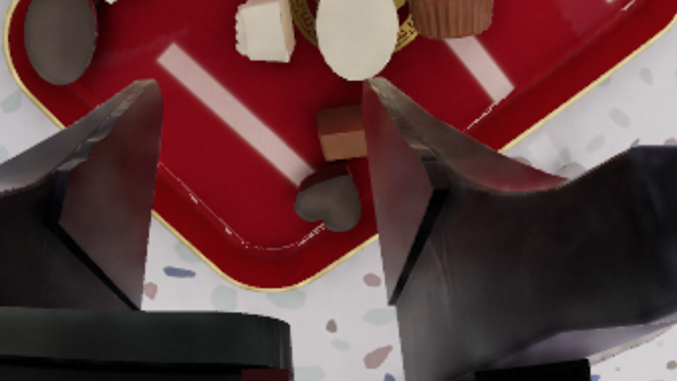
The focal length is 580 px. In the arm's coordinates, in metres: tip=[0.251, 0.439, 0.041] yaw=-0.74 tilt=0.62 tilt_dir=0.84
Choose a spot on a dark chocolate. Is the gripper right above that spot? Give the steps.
Dark chocolate: pixel (339, 198)
Going straight down, the gripper lands at: (263, 25)
Error right in the image: about 0.027 m
Error up in the image: about -0.074 m
Image right, in the arm's axes = (cos(yaw), sin(yaw)) = (cos(-0.74), sin(-0.74)) = (0.738, -0.674)
Image up, in the arm's axes = (-sin(yaw), cos(yaw)) = (0.674, 0.738)
Move = error right * image right + error up * image up = 0.027 * (0.738, -0.674) + (-0.074) * (0.674, 0.738) = (-0.030, -0.073) m
New position = tip + move = (0.251, 0.439) + (-0.030, -0.073) = (0.221, 0.366) m
Length of the move = sqrt((-0.030)^2 + (-0.073)^2) = 0.079 m
Lined up (within 0.02 m)? 0.079 >= 0.02, so no
